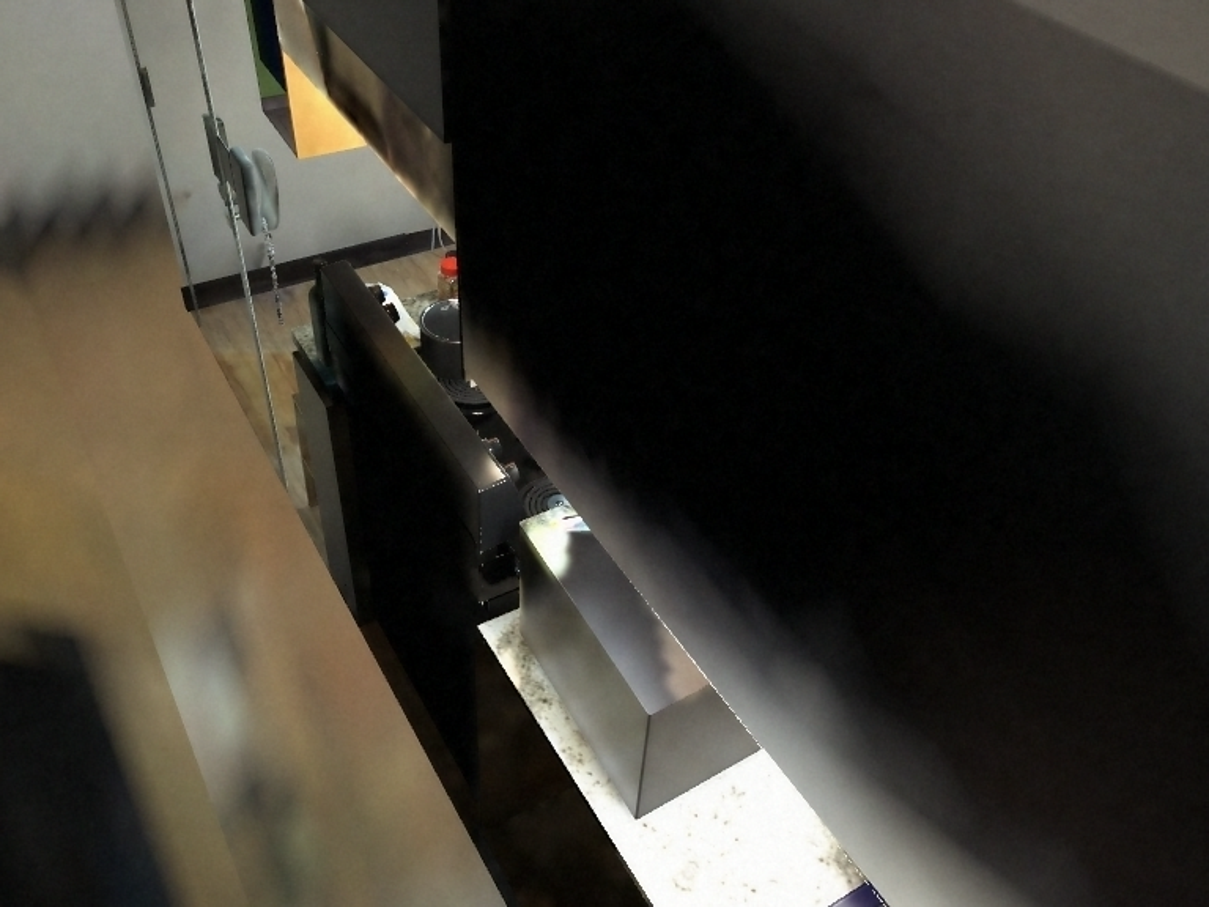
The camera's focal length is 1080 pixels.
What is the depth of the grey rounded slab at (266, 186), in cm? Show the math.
Real span ≈ 19.3 cm
Endpoints: (261, 148), (273, 229)
Span in pixels = √((273 - 261)² + (229 - 148)²) = 82 px
Depth = focal length × real span / span in pixels = 1080 × 19.3 / 82 = 254.2 cm
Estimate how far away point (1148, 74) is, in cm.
55.6
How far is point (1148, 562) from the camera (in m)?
0.65
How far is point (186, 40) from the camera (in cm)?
352.6
